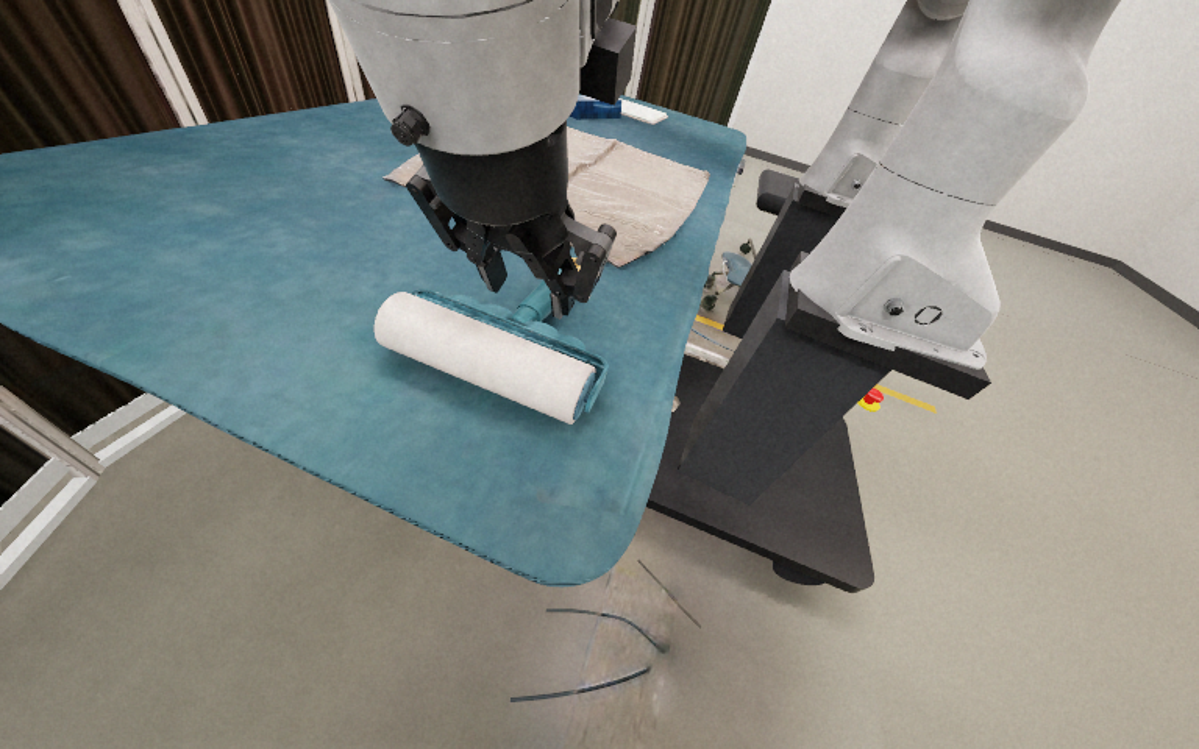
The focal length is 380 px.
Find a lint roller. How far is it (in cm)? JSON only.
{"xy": [459, 336], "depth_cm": 26.4}
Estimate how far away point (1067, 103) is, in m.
0.288
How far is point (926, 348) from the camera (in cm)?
40.5
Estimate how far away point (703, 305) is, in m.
1.725
